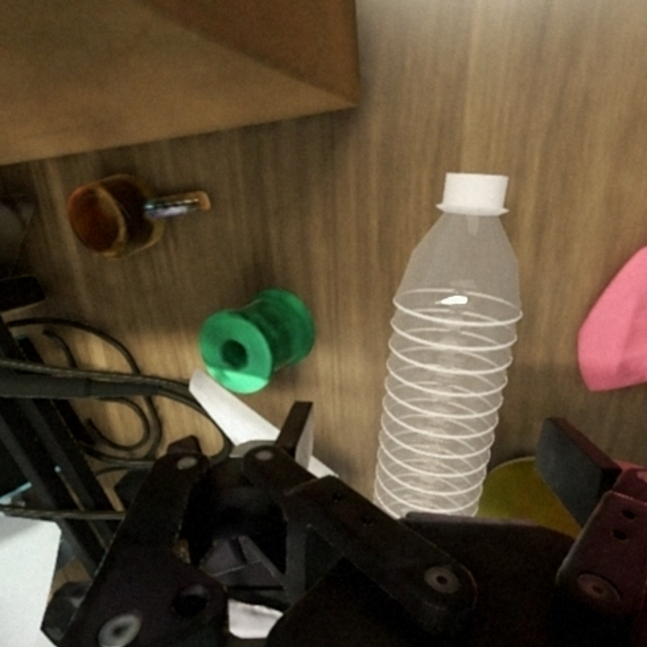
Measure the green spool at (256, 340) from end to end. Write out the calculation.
Physical size ≈ 7.1 cm
Edge pixels: (206, 366), (310, 314)
Size in pixels = √((310 - 206)² + (366 - 314)²) = 116 px
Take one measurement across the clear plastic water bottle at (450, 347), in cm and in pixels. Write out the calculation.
Physical size ≈ 5.8 cm
Edge pixels: (389, 341), (510, 353)
Size in pixels = √((510 - 389)² + (353 - 341)²) = 122 px
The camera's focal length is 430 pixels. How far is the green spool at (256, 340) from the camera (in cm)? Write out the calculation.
Distance = focal length × physical size / size in pixels = 430 × 7.1 / 116 = 26.3 cm
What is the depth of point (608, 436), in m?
0.24
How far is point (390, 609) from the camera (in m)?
0.07
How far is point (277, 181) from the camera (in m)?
0.25
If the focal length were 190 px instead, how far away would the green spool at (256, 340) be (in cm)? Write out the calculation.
Distance = focal length × physical size / size in pixels = 190 × 7.1 / 116 = 11.6 cm
